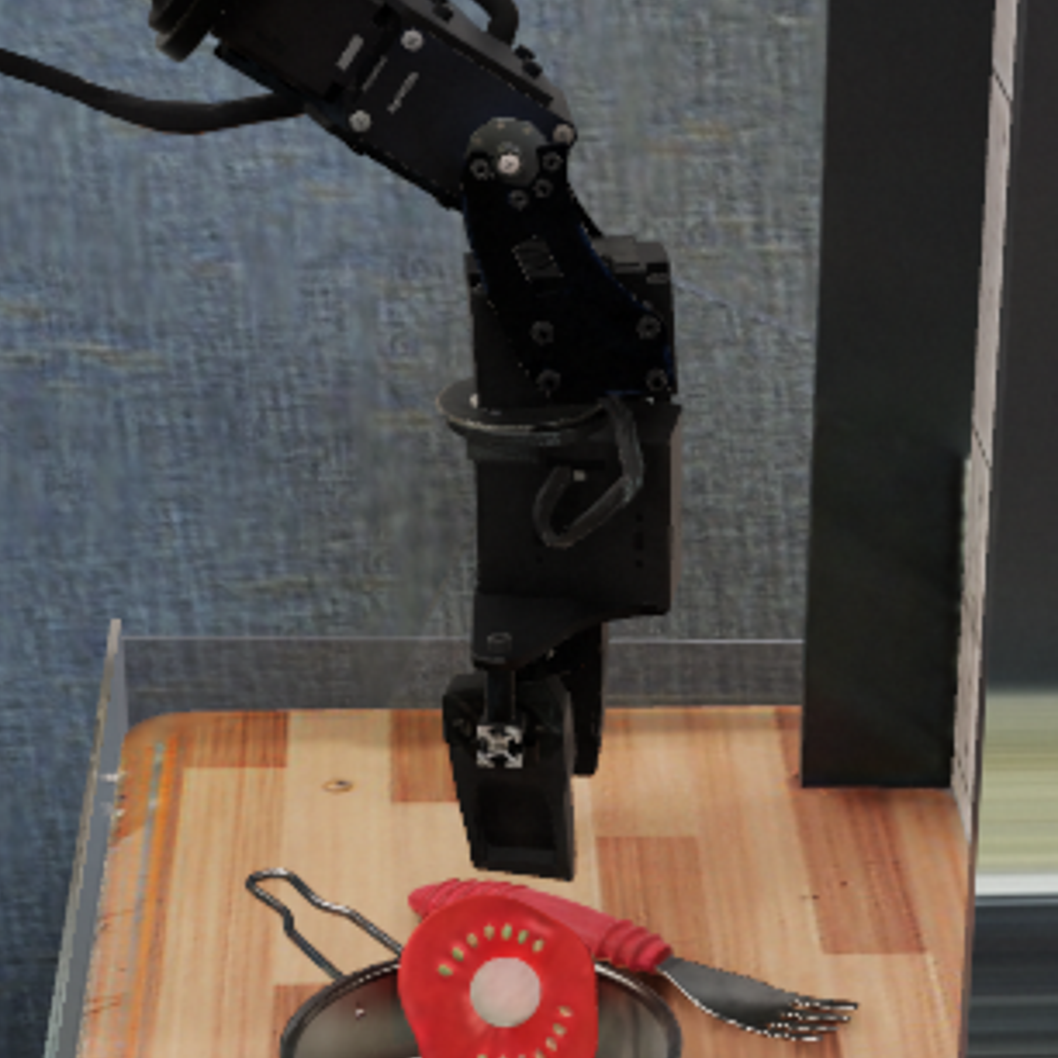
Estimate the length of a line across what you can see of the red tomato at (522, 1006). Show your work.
True size ≈ 4.9 cm
Opposite edges: (404, 1006), (597, 1006)
Size in pixels = 597 − 404 = 193 px
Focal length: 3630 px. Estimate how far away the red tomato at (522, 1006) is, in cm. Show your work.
Depth = focal length × true size ÷ size in pixels = 3630 × 4.9 ÷ 193 = 92.2 cm
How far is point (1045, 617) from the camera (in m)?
0.730
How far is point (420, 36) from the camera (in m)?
0.811
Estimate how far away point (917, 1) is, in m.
1.010
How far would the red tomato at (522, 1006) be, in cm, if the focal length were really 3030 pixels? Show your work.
Depth = focal length × true size ÷ size in pixels = 3030 × 4.9 ÷ 193 = 76.9 cm
